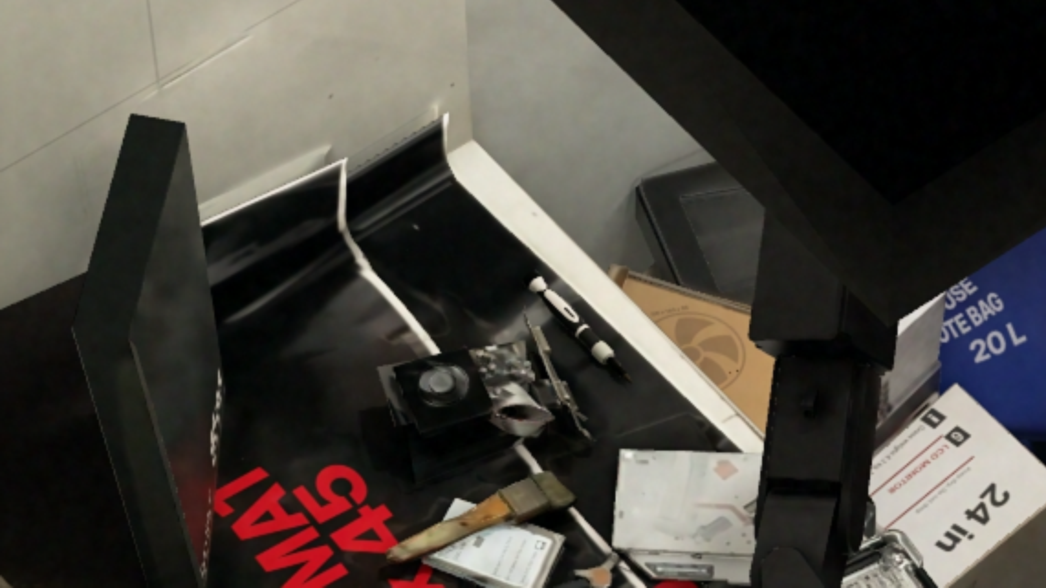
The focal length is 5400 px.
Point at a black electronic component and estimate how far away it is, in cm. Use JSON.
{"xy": [444, 389], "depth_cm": 446.3}
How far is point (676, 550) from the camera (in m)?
4.419
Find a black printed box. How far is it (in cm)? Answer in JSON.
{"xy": [169, 310], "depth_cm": 422.6}
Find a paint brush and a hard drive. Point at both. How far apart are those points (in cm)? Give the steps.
Paint brush: pixel (506, 508), depth ≈ 442.9 cm
Hard drive: pixel (475, 555), depth ≈ 441.4 cm
Offset in the image plane ≈ 4.5 cm
Depth offset = 442.9 − 441.4 = 1.5 cm
Total distance = √(offset in the image plane² + depth offset²) = √(4.5² + 1.5²) = 4.7 cm
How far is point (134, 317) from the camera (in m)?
4.124
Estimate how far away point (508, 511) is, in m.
4.427
